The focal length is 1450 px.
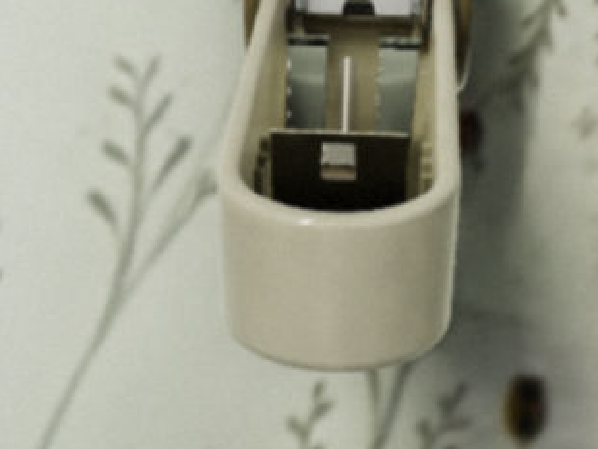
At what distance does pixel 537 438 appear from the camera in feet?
0.62

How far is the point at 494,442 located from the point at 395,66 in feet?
0.19

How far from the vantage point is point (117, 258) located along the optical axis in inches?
7.61

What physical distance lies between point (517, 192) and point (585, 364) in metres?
0.02

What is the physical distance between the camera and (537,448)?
18.9 cm

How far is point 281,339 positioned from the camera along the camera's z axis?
12.7 cm

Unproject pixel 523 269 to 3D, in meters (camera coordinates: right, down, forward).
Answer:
(0.030, 0.006, 0.191)

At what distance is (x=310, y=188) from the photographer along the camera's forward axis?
13.2 cm

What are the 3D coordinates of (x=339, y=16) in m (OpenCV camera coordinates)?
(0.005, -0.025, 0.174)

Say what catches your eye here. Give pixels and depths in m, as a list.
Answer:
- beige small stapler [362,142]: 0.129 m

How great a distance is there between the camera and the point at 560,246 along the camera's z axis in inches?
7.50

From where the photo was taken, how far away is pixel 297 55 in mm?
159

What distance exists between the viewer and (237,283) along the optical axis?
0.13 m

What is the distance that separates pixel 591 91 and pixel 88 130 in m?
0.07
